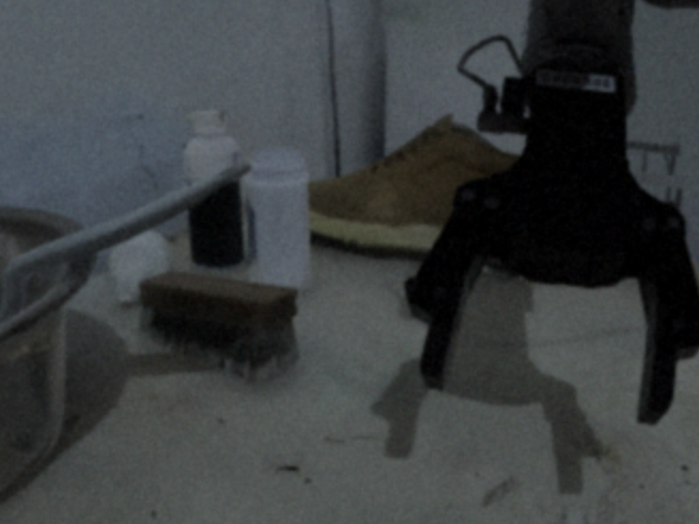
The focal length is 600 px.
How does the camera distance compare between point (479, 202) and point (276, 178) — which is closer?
point (479, 202)

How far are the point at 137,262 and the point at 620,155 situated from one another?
1.082 feet

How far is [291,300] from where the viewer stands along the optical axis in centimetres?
32.2

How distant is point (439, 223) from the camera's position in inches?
19.47

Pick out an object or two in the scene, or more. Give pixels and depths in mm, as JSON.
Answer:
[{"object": "grey long handled utensil", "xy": [97, 236], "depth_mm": 226}, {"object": "wooden scrub brush", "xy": [195, 317], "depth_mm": 335}, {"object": "white bottle", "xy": [287, 191], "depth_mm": 415}]

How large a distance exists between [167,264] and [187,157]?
3.56 inches

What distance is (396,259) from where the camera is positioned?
20.39 inches

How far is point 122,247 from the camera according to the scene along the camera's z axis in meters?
0.418

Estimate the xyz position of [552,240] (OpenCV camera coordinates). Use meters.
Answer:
(0.073, -0.007, 0.205)

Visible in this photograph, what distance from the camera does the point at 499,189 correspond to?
221 mm

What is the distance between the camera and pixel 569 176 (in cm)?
21.9

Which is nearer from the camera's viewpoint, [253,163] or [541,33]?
[541,33]

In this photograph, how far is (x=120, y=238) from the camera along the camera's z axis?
0.224 metres

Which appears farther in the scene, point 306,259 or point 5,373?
point 306,259

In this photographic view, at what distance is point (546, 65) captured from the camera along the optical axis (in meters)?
0.252

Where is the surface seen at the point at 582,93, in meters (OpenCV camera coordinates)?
(0.103, -0.072, 0.240)

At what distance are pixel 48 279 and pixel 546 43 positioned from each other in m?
0.274

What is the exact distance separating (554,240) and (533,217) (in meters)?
0.013
